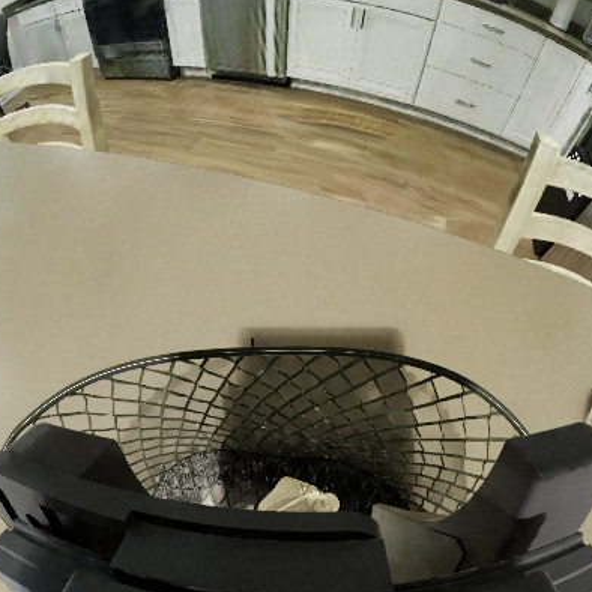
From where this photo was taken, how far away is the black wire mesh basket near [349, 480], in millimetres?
170 millimetres.
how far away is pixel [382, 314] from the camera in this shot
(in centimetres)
22.5 centimetres.
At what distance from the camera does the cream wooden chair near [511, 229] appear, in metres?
0.395 metres.
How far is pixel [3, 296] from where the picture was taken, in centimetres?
22.0 centimetres.
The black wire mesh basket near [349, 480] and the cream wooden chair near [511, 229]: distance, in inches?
15.8 inches.
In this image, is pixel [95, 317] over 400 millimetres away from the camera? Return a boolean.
False
